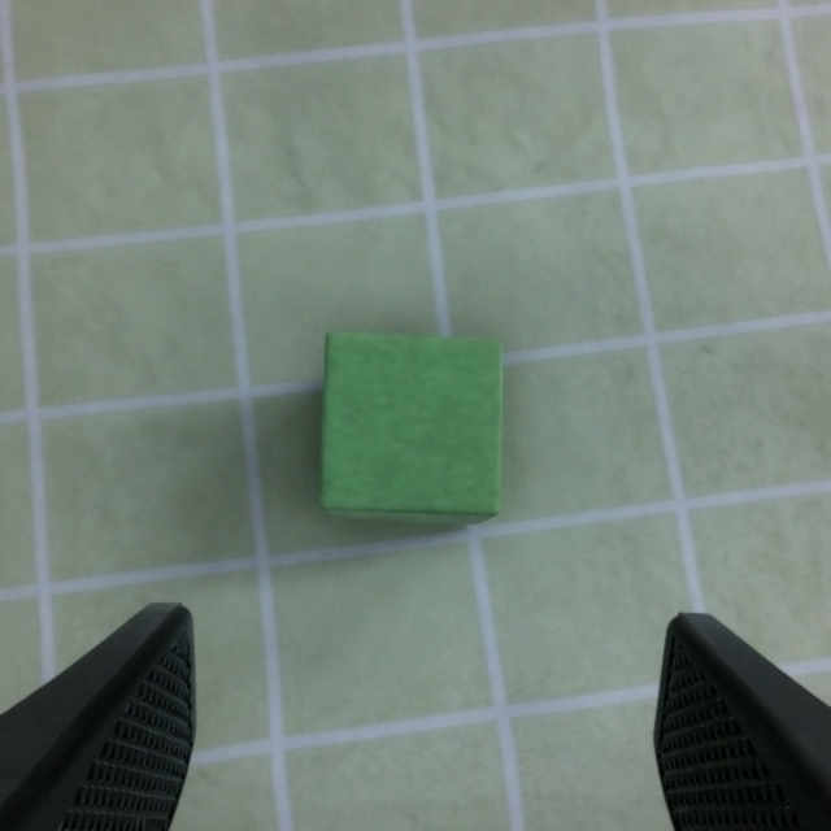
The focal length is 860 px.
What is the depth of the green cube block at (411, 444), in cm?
17.1
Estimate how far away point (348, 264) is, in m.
0.201
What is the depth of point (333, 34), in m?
0.206
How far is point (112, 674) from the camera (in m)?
0.090
